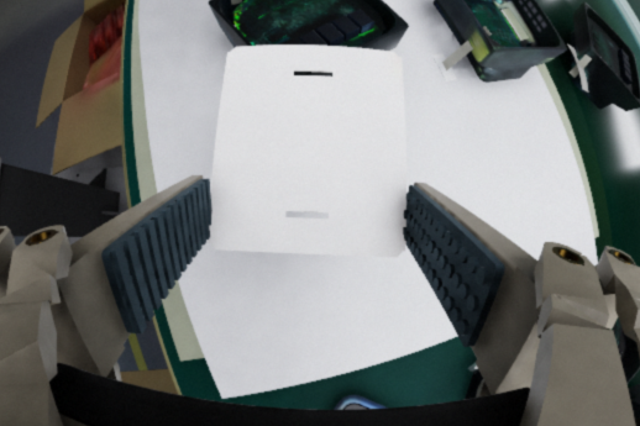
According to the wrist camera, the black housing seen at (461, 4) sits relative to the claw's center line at 11.9 centimetres up.
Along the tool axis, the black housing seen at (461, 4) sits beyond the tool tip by 9.7 centimetres.
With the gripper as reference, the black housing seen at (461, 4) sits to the right.
